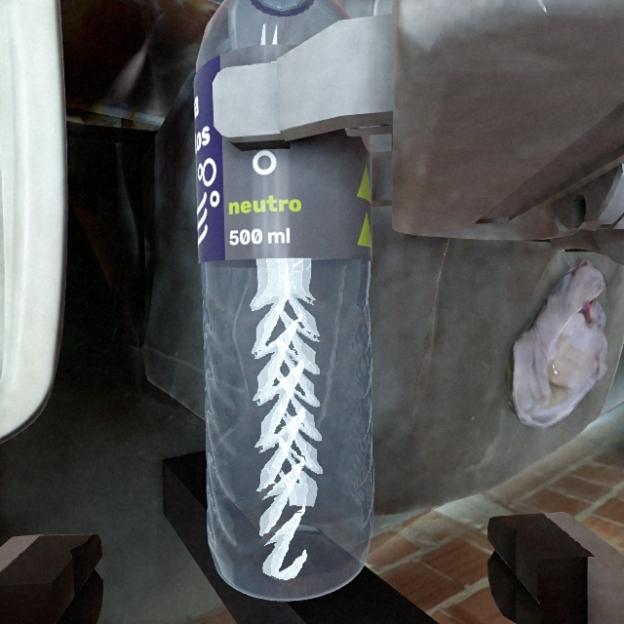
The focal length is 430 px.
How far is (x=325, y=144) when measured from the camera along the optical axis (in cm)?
12.7

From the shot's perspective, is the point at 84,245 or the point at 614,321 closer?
the point at 614,321

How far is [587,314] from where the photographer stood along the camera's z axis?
22.94 inches

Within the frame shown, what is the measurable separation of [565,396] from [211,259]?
56.3 centimetres

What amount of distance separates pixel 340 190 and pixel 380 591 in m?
0.654

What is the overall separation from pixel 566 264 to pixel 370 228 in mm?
497

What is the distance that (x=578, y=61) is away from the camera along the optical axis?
0.202 feet

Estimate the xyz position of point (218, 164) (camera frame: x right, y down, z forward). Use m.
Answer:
(-0.028, -0.044, 0.130)

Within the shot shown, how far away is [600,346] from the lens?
58.2 cm

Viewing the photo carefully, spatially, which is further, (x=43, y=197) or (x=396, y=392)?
(x=396, y=392)

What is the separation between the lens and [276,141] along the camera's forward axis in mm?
118

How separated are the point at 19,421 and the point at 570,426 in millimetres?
692

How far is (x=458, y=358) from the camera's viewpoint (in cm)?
45.5

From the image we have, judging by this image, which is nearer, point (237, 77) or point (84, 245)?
point (237, 77)

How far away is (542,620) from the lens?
7.0 cm

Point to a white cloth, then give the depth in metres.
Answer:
(566,362), 0.573 metres

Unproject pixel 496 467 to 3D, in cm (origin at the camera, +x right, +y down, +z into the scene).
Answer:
(23.9, 20.1, 56.1)

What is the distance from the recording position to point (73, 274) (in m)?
0.893
